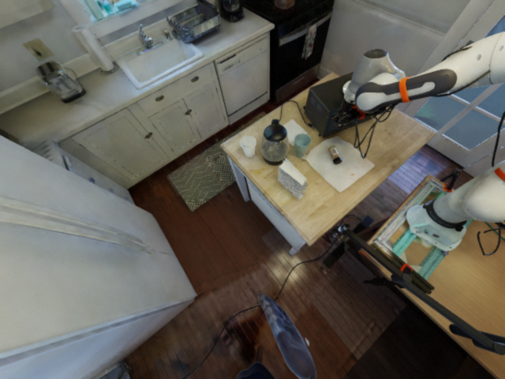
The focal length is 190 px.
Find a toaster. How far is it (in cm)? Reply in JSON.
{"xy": [59, 88], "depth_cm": 139.9}
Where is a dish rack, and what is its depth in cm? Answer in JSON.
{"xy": [203, 6], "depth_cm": 169.2}
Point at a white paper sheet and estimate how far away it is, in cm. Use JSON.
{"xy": [342, 174], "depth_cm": 103.2}
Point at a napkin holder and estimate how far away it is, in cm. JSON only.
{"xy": [301, 179], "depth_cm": 85.2}
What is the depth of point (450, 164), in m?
1.988
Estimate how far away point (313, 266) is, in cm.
167.2
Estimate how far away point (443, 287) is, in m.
0.816
